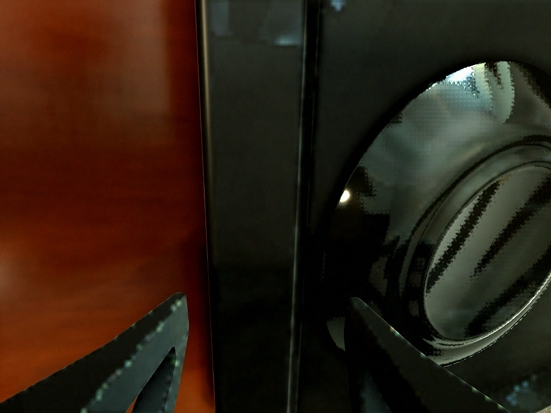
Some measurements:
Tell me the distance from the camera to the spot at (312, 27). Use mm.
approx. 106 millimetres
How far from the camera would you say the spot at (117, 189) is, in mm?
approx. 116 millimetres
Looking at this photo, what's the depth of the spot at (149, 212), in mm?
approx. 122 millimetres
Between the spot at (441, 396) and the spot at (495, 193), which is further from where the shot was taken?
the spot at (495, 193)
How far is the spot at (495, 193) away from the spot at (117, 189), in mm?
approx. 134 millimetres
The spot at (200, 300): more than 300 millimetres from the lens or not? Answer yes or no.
no
